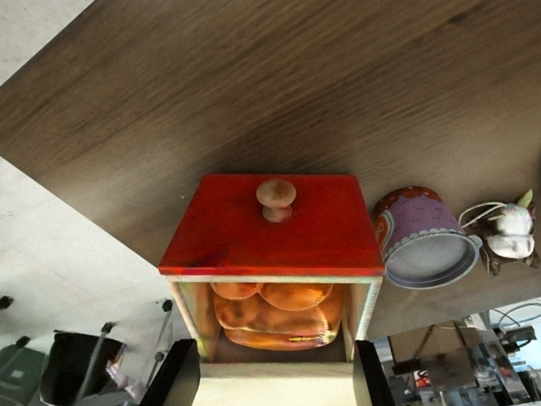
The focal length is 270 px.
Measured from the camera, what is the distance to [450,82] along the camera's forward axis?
0.161 m

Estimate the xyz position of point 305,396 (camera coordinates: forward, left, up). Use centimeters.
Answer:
(21.0, -2.7, -13.9)

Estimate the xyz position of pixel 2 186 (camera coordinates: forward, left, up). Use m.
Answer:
(1.242, 1.072, 0.079)

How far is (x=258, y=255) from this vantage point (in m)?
0.148

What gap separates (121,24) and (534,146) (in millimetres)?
290

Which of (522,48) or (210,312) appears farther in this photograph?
(210,312)

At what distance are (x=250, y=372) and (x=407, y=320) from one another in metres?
0.244

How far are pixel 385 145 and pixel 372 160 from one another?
0.015 m

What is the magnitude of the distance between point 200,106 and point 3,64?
111.2 centimetres

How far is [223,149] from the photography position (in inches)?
8.21

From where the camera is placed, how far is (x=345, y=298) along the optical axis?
222 mm

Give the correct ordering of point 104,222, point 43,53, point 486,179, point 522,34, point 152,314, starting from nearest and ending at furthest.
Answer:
point 522,34 < point 43,53 < point 486,179 < point 104,222 < point 152,314

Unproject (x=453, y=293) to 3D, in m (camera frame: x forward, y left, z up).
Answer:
(0.304, -0.213, -0.104)

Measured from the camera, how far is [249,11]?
149 mm

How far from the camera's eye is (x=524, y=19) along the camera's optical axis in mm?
135

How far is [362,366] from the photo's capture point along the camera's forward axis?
0.093m

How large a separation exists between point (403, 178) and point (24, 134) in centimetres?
28.6

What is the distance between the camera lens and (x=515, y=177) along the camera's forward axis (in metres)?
0.200

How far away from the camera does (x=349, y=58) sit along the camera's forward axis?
158 mm

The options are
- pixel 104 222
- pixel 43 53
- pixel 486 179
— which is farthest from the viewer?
pixel 104 222

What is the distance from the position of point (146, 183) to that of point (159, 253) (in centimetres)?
8.9

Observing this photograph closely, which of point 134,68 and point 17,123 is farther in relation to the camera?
point 17,123

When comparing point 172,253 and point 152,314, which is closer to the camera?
point 172,253
